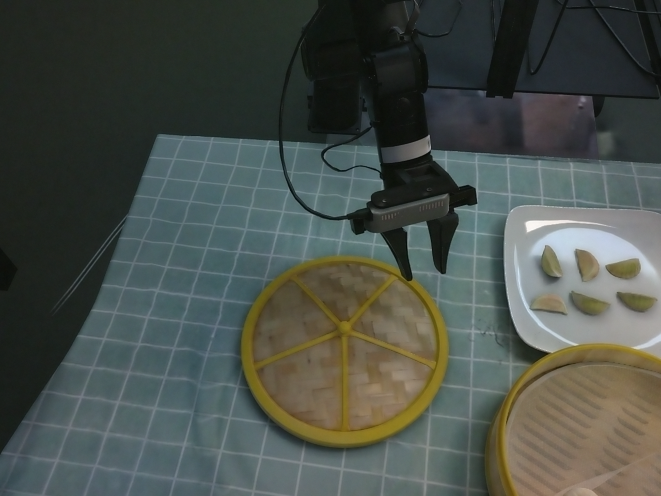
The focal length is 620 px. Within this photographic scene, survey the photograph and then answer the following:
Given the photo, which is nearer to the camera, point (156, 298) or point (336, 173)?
point (156, 298)

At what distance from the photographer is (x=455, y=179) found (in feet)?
3.087

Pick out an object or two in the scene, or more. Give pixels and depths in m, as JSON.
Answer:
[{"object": "bamboo steamer lid", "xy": [340, 389], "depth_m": 0.728}, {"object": "peach dumpling", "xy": [549, 304], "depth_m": 0.799}, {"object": "green dumpling", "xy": [592, 308], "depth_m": 0.788}, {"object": "bamboo steamer basket", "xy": [496, 468], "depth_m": 0.651}]

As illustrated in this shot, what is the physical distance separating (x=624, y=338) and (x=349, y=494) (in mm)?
393

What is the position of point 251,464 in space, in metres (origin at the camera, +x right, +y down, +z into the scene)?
(-0.090, 0.246, 0.704)

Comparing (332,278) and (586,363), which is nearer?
(586,363)

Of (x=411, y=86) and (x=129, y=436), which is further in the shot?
(x=129, y=436)

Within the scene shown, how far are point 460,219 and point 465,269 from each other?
85mm

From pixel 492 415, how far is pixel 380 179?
38.6cm

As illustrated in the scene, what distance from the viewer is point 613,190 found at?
0.920 meters

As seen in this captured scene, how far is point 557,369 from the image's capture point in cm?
72.9

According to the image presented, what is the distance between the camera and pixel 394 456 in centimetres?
70.6

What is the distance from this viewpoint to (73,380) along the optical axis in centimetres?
77.2

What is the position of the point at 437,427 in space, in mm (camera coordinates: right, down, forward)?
(125, 210, 726)

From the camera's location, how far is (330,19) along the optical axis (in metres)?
0.837

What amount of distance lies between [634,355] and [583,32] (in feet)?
2.312

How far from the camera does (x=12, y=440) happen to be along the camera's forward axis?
731 mm

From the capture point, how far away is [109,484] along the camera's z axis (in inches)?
27.50
